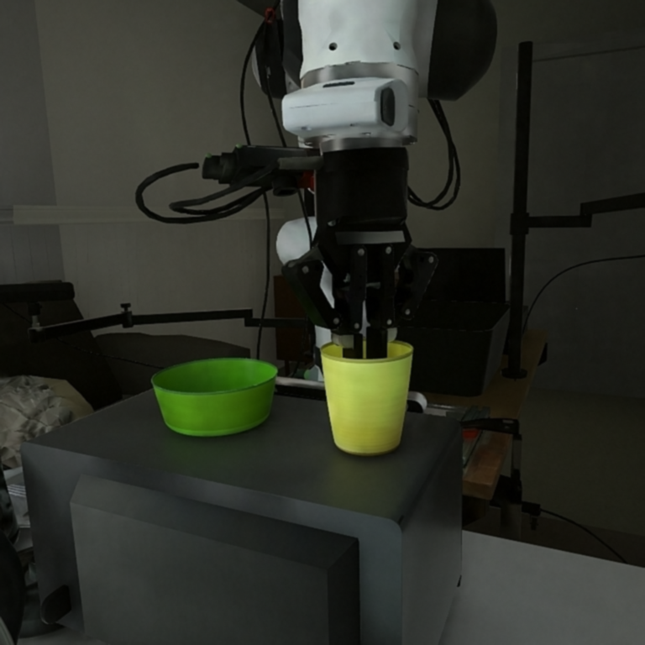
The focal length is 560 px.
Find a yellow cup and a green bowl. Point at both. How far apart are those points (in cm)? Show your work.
Yellow cup: at (350, 390), depth ≈ 43.3 cm
Green bowl: at (209, 399), depth ≈ 47.9 cm
Difference in the image plane ≈ 12.0 cm
Depth difference = 47.9 − 43.3 = 4.6 cm
Straight-line distance = √(difference in the image plane² + depth difference²) = √(12.0² + 4.6²) = 12.9 cm
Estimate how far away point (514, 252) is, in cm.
130.0
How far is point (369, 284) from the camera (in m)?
0.44
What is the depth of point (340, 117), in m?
0.34
